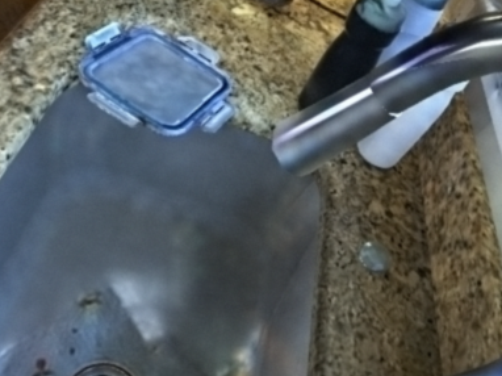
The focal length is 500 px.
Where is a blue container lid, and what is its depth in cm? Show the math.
Pixel: (184, 95)
Endpoints: (78, 69), (228, 92)
Size in pixels = √((228 − 78)² + (92 − 69)²) = 152 px
True size ≈ 21.0 cm
Distance from the camera = focal length × true size ÷ size in pixels = 500 × 21.0 ÷ 152 = 69.1 cm
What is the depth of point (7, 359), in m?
0.656
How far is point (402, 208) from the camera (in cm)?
70.9
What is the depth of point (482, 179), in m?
0.640
